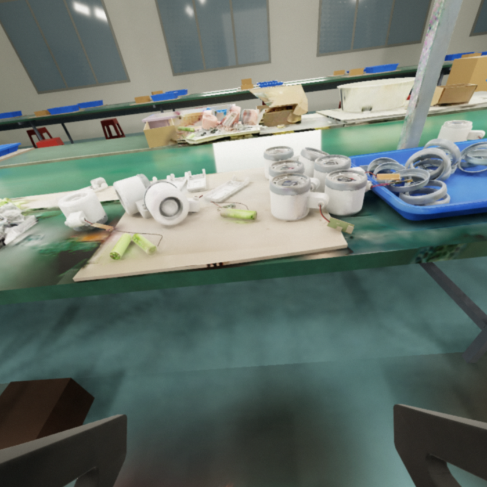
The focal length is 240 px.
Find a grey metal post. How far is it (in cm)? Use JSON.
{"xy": [422, 102], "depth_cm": 47.4}
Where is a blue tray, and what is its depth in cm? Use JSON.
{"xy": [472, 196], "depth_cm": 36.6}
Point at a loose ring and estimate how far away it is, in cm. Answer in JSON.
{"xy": [468, 149], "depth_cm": 43.7}
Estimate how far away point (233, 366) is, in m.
0.940
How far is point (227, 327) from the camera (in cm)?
109.1
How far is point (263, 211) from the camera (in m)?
0.387
